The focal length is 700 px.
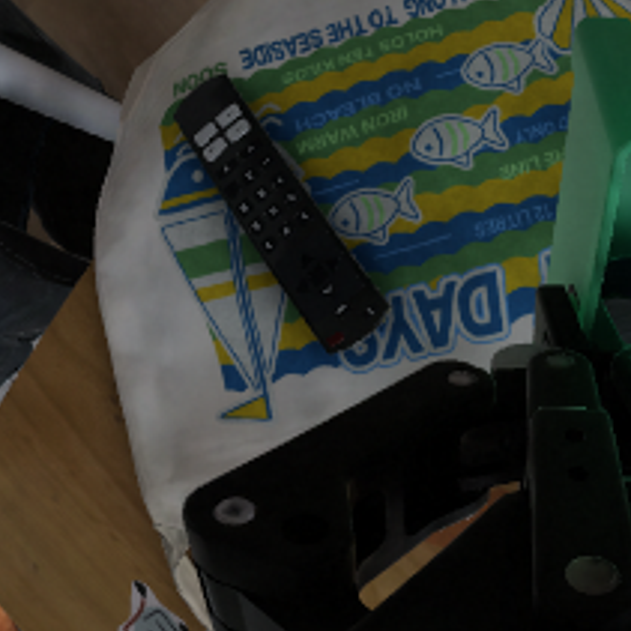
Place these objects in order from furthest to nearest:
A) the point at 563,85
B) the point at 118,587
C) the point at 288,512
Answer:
the point at 118,587 → the point at 563,85 → the point at 288,512

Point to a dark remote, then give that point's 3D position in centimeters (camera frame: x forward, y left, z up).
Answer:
(252, 177), at (33.2, 3.1, 6.5)

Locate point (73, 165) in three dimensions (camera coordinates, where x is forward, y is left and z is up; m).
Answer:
(1.264, 0.472, 0.267)

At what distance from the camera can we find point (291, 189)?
0.325 metres

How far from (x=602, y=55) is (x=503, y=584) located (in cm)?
10.3

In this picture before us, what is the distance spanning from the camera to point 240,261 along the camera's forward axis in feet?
1.149

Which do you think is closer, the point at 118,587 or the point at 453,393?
the point at 453,393

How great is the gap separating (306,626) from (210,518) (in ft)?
0.059

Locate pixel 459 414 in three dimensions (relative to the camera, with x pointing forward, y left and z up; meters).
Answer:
(0.110, -0.023, -0.016)

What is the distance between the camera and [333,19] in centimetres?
33.8

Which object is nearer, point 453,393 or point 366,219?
point 453,393

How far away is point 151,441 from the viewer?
355 mm

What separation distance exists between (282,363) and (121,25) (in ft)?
4.569

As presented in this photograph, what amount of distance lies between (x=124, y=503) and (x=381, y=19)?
297 millimetres

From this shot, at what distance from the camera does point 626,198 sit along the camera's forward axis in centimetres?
17.4

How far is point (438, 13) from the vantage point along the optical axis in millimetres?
320

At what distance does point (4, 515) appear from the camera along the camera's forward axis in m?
0.407

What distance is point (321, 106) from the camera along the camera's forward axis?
339 millimetres
